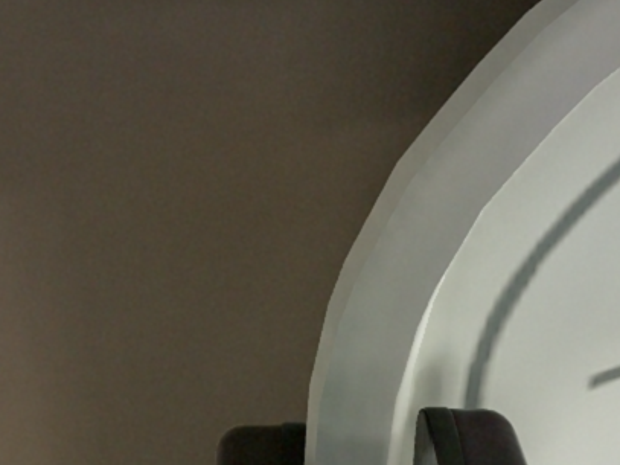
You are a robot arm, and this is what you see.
If I'm looking through this camera, how far away is the point at [291, 438] (inches)?
Answer:
2.9 inches
Checking: how far is the point at [558, 211] from my camera right now (inches)?
Answer:
2.9 inches
Quick check: how far is the point at [291, 438] from the point at [527, 8] (inches)?
Answer:
2.5 inches
Tell me the distance between the point at [346, 66] and the point at [168, 81]. In inches, please.
Answer:
0.8 inches
Find the distance between the point at [346, 66] and the camera. In inches, please.
Answer:
4.4 inches
